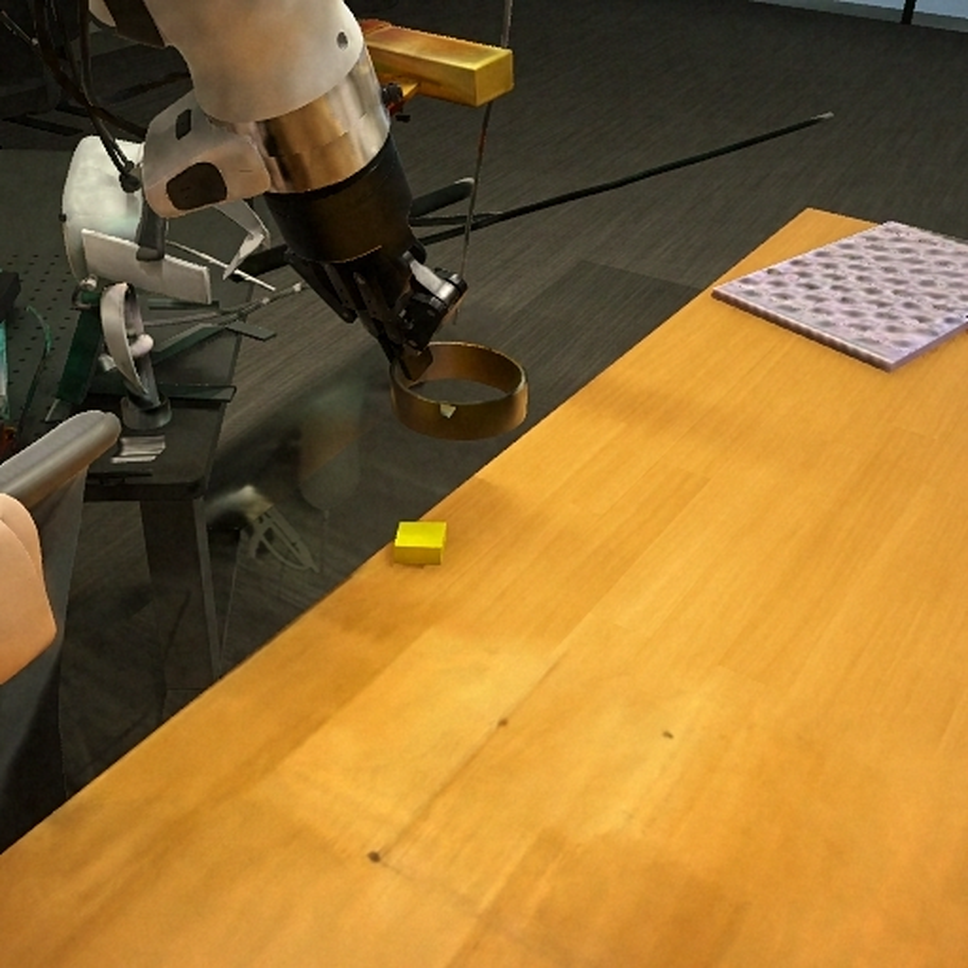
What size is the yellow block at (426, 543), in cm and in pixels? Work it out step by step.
True size ≈ 3.0 cm
Opposite edges: (395, 543), (444, 543)
Size in the image = 444 - 395 = 49 px
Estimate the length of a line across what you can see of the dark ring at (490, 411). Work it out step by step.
True size ≈ 8.3 cm
Opposite edges: (391, 390), (527, 390)
Size in the image = 527 - 391 = 136 px
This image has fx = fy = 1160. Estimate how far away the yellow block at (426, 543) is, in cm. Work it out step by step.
Distance = focal length * true size / size in the image = 1160 * 3.0 / 49 = 71.0 cm
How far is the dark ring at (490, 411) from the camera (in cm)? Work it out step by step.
Distance = focal length * true size / size in the image = 1160 * 8.3 / 136 = 70.8 cm
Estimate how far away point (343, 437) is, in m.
2.509
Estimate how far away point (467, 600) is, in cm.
70.1
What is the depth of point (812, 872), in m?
0.544
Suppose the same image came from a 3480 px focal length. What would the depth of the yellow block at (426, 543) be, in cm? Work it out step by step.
Distance = focal length * true size / size in the image = 3480 * 3.0 / 49 = 213.1 cm
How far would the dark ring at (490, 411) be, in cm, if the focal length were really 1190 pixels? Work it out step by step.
Distance = focal length * true size / size in the image = 1190 * 8.3 / 136 = 72.6 cm
